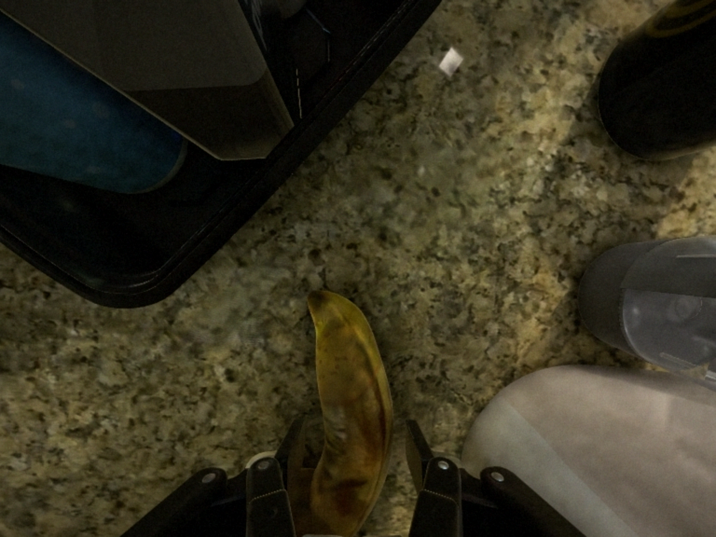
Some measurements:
From the lens, point (379,142) is about 14.1 centimetres away.
From the lens, the banana @ (347,475) is about 11.8 centimetres away.
From the lens, point (701,63) is about 10.3 centimetres away.
From the lens, point (188,282) is about 14.2 centimetres away.
From the lens, point (350,229) is about 14.4 centimetres away.
From the lens, point (301,457) is about 12.6 centimetres away.
From point (701,63) to the banana @ (347,475) it is 25.5 centimetres.
Point (80,345) is at a depth of 14.3 centimetres.
